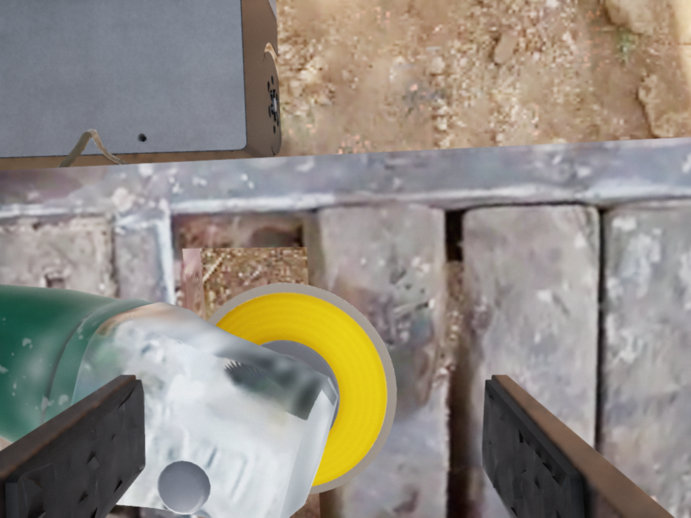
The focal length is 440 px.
Pixel (x=257, y=392): nearer than 2 cm to the end effector's fingertips? Write 1 for yes and 0 for no.

0

How close are the fingertips to pixel (x=106, y=317), distance-wise?

9.4 cm

How far in front of the end effector tip, along its axis, is pixel (x=138, y=355)?

3.6 cm

Need to know: does aligning with pixel (x=138, y=355) require a leftward move of the jaws? Write 1 for yes and 0 for no.

1

